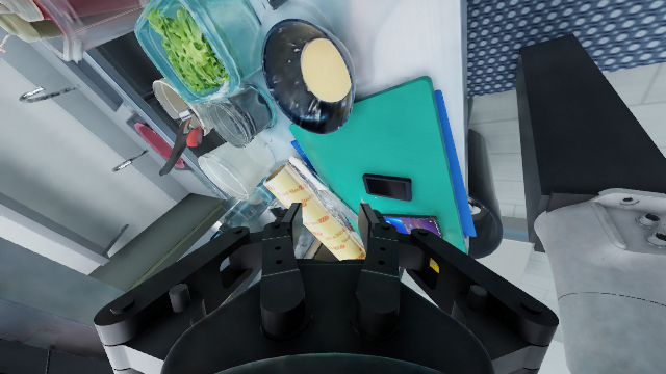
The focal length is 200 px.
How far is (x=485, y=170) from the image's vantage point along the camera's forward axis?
2.929 ft

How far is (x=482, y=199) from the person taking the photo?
737mm

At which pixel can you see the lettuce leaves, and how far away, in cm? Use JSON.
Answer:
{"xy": [191, 52], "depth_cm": 32.3}

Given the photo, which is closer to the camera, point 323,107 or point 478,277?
point 478,277

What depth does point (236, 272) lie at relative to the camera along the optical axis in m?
0.102

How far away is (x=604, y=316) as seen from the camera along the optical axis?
23.2 centimetres

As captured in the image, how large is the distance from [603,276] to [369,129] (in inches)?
14.80

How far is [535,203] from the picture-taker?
382 mm

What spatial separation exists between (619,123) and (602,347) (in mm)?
423

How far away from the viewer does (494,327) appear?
0.207 feet

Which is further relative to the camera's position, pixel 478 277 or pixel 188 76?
pixel 188 76

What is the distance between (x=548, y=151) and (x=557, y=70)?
40.8 centimetres

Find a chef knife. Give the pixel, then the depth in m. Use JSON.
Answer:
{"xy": [352, 215], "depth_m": 0.635}

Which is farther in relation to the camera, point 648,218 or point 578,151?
point 578,151

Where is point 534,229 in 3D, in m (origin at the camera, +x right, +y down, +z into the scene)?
(0.388, 0.081, 0.386)

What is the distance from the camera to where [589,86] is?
0.487m

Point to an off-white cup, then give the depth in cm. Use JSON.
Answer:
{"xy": [175, 104], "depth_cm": 53.4}

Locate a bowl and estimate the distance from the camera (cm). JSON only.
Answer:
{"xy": [314, 77], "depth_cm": 37.1}

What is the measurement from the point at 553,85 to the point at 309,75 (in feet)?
2.193

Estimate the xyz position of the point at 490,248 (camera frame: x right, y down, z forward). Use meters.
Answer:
(0.676, 0.265, 0.860)

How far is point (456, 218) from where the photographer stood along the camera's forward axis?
1.440 ft

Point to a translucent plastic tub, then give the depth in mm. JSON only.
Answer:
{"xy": [233, 174], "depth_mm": 539}
